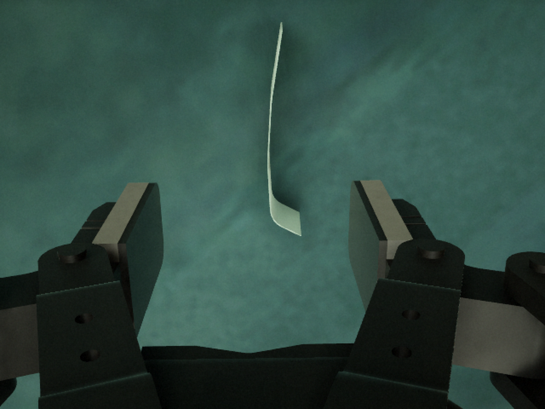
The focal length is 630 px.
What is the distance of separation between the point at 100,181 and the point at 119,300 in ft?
0.439

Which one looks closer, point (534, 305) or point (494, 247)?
point (534, 305)

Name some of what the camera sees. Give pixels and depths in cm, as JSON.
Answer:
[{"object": "pale curved strip", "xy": [287, 221], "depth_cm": 20.9}]

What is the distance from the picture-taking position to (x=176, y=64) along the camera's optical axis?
202 mm

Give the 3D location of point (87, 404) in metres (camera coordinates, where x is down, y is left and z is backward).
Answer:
(0.021, 0.019, -0.066)

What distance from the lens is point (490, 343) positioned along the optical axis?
0.111 meters

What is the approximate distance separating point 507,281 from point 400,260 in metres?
0.018

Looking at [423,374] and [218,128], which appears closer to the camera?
[423,374]

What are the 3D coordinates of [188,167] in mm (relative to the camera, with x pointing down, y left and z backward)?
(-13, 29, -215)

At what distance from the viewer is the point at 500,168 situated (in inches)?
8.52

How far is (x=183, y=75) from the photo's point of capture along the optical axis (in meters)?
0.203

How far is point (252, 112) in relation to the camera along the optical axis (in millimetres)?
208

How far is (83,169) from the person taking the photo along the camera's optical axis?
8.48 inches

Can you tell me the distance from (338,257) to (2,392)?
13.8 centimetres

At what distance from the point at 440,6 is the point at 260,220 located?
92 millimetres

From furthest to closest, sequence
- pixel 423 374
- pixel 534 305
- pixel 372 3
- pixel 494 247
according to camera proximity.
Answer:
1. pixel 494 247
2. pixel 372 3
3. pixel 534 305
4. pixel 423 374

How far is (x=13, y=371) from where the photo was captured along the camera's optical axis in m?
0.112

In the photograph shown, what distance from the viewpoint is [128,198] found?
0.142 m
